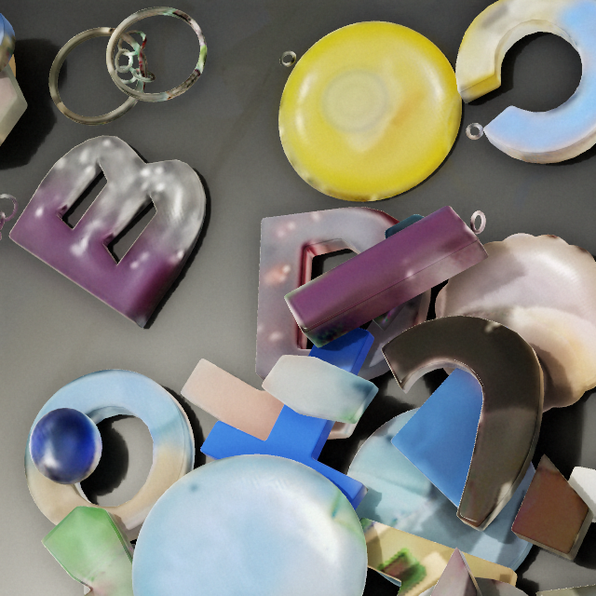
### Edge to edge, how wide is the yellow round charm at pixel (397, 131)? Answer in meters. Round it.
0.05 m

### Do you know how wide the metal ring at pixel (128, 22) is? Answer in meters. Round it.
0.03 m

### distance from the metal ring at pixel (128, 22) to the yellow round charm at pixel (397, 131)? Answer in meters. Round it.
0.08 m

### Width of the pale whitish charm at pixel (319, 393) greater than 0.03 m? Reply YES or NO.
NO

